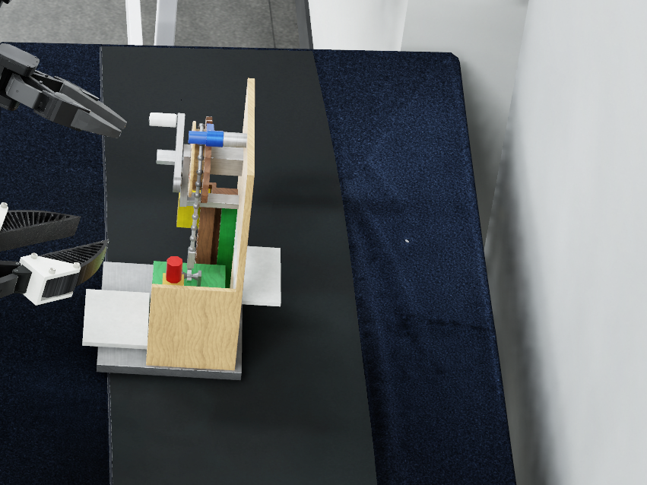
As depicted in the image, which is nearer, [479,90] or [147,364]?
[147,364]

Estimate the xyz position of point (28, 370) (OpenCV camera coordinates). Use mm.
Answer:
(-338, 147, 3337)

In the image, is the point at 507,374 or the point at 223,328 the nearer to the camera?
the point at 223,328

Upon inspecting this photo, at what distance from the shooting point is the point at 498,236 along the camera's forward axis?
3.988 metres

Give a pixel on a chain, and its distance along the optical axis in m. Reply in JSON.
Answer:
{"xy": [190, 260], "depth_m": 3.324}

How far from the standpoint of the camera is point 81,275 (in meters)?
3.101

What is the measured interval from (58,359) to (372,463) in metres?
0.387

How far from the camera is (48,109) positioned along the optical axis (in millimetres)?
3248

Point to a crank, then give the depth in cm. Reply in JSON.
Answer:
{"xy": [172, 119], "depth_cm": 326.8}

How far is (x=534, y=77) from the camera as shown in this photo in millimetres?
3757

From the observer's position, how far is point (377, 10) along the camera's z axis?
13.593ft

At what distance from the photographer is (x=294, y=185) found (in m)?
3.632

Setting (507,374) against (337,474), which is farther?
(507,374)

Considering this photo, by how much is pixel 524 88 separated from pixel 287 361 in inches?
25.19

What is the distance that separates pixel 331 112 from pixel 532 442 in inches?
19.78

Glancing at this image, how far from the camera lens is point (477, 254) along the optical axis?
3568 mm

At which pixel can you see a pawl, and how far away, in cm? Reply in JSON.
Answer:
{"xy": [214, 141], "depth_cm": 321.3}

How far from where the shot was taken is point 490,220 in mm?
4072

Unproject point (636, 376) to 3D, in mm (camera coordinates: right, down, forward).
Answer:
(324, 139, 3013)

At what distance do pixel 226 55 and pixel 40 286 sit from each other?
847 millimetres
